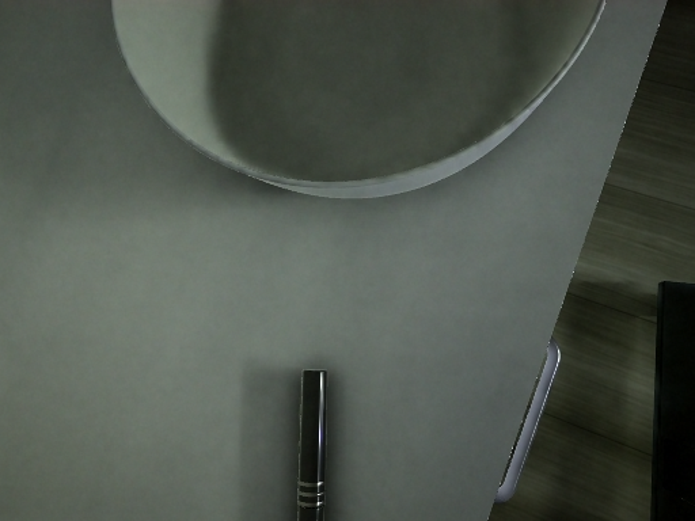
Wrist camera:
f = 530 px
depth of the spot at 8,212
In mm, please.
The camera is 261 mm from the spot at 8,212.
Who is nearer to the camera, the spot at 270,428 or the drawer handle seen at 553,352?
Pretty sure it's the spot at 270,428.
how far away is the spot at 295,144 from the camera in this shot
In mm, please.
The depth is 230 mm.
